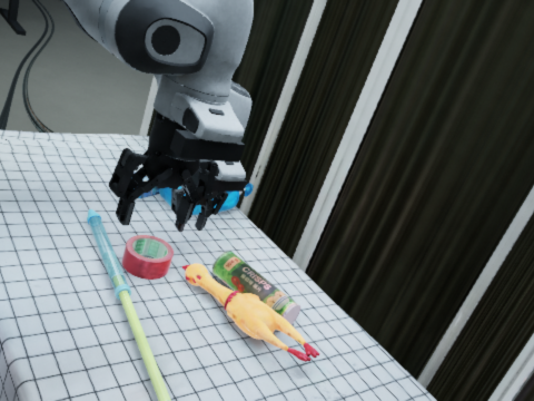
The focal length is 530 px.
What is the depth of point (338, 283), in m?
1.612
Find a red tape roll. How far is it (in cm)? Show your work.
Pixel: (164, 262)
Endpoints: (124, 250), (170, 263)
Size in pixels = √((170 − 124)² + (263 − 250)²) = 48 px
Physical size ≈ 9.8 cm
Depth = focal length × physical size ÷ size in pixels = 530 × 9.8 ÷ 48 = 108.2 cm
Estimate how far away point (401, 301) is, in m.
1.609
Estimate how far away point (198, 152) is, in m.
0.637
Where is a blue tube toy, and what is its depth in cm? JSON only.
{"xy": [151, 367], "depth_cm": 87.7}
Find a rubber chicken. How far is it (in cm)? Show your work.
Pixel: (255, 323)
Endpoints: (238, 327), (260, 300)
Size in pixels = √((260 − 238)² + (327 − 300)²) = 35 px
Physical size ≈ 6.8 cm
Depth = focal length × physical size ÷ size in pixels = 530 × 6.8 ÷ 35 = 103.0 cm
